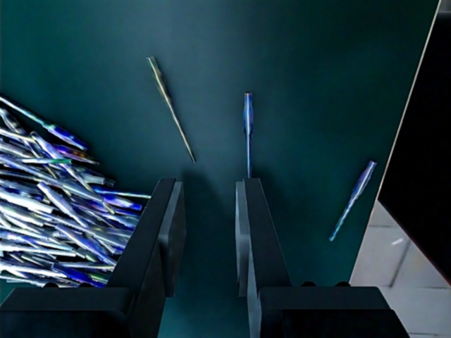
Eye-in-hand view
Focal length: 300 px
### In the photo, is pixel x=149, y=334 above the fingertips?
No.

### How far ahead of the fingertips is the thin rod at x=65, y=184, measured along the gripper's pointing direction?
1.0 centimeters along the approach axis.

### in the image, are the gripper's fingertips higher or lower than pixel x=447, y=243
The gripper's fingertips are higher in the image.

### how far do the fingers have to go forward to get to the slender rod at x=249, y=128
The slender rod at x=249, y=128: 2.0 centimeters.

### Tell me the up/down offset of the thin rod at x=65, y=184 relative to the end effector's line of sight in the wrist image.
0.6 centimeters up in the tool frame.

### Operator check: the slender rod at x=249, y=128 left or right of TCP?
Looks like right.

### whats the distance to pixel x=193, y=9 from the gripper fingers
It's 8.1 centimeters.

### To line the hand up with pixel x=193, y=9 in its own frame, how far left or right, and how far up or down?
It's 0.6 centimeters left and 7.7 centimeters up.

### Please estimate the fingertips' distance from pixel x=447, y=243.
Pixel x=447, y=243 is 16.1 centimeters away.

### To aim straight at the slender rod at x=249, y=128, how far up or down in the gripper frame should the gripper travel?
Move 3.0 centimeters up.

